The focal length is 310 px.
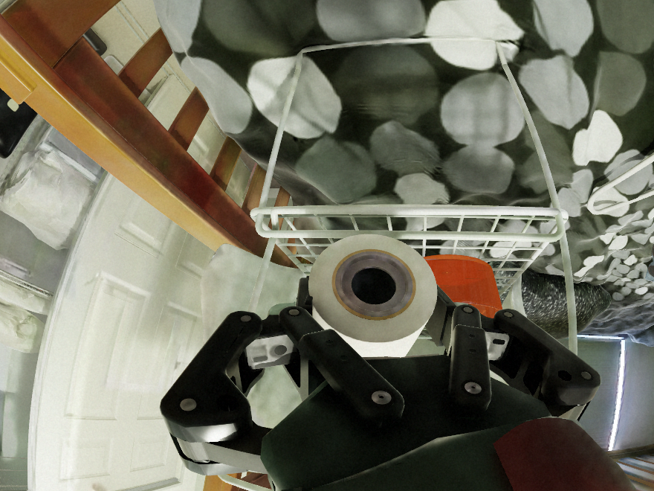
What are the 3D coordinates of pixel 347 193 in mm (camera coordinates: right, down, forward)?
(27, -68, 397)

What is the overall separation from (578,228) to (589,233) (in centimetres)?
2.5

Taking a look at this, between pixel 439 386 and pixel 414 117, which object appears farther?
pixel 414 117

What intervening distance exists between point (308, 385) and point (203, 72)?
33.6 cm

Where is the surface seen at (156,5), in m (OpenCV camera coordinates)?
(-0.192, -0.275, 0.239)

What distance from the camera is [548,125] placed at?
25.3 centimetres

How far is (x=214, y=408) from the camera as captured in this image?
0.07 meters

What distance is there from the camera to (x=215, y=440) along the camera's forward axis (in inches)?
2.52

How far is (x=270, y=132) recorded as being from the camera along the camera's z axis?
34.5 cm

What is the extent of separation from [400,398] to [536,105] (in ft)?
1.05

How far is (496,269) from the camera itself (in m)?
0.28

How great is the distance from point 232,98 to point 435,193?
0.30 metres

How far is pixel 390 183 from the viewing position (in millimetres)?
412

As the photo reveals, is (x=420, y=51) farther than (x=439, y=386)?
Yes

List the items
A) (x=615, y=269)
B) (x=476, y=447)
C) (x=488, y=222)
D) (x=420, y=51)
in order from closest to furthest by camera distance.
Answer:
(x=476, y=447)
(x=420, y=51)
(x=488, y=222)
(x=615, y=269)

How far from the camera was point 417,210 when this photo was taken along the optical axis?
19.9 cm

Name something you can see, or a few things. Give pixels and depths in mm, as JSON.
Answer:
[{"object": "white clothes hanger", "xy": [594, 193], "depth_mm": 305}, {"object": "white wire rack", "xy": [259, 215], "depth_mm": 240}]

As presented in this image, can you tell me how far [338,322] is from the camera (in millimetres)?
127
